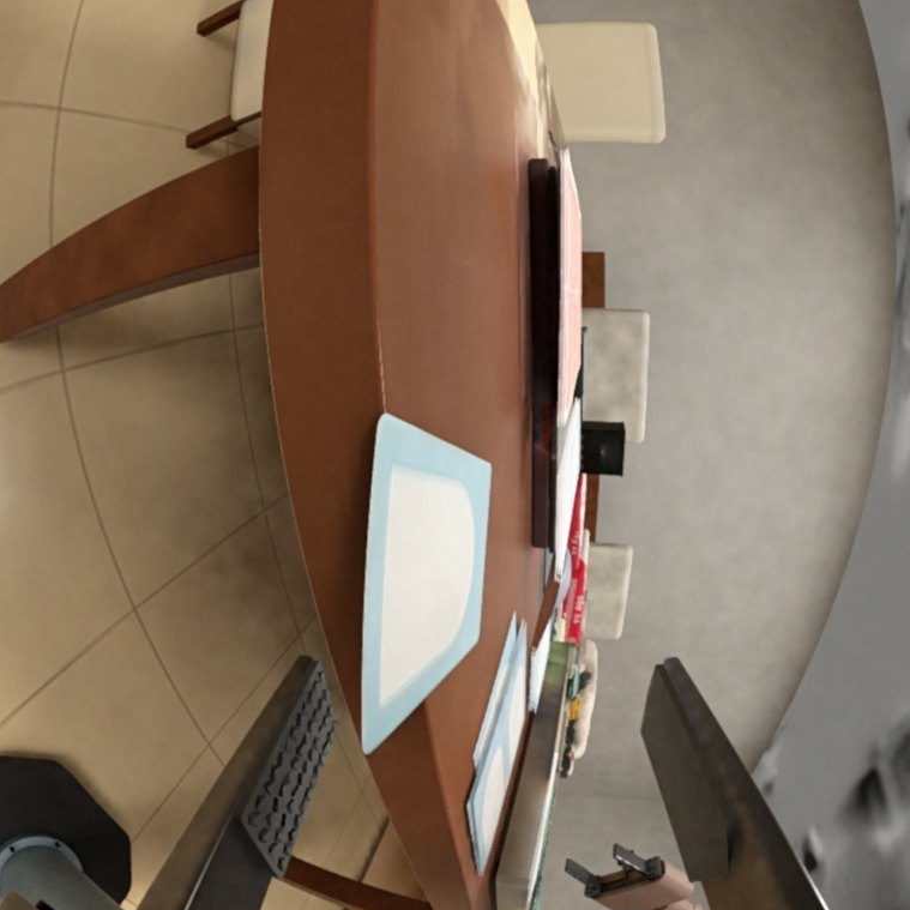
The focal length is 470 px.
finger alignment to the spot at pixel [343, 16]	Left by 0.043 m, then up by 0.189 m.
the rounded blue arch card at [427, 610] left/right from fingers	Left by 0.023 m.
the spot at pixel [284, 437] separation from fingertips	0.100 m.
forward reach from the jaw tips to the rounded blue arch card at [427, 610]	0.056 m.
the spot at pixel [446, 856] lateral offset from the gripper axis	Left by 0.030 m.
vertical end effector jog to the spot at pixel [446, 856] in wrist frame	Down by 0.218 m.
